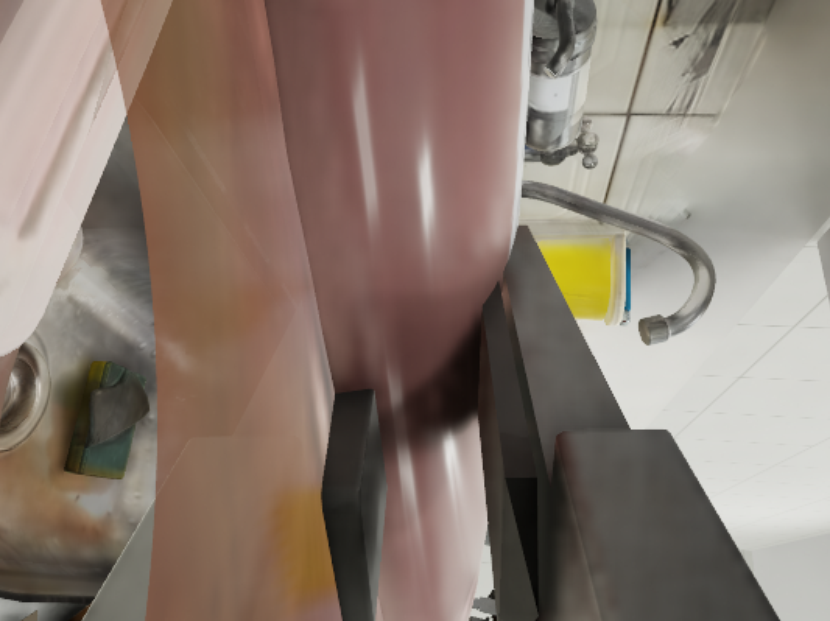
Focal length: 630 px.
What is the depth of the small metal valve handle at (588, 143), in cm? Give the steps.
Real size ≈ 4.9 cm
Edge pixels: (588, 118), (588, 169)
Size in pixels = 169 − 118 = 51 px
Distance = focal length × real size ÷ size in pixels = 630 × 4.9 ÷ 51 = 60.5 cm
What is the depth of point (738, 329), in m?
1.041
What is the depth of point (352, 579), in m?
0.043
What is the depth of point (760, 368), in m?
1.183
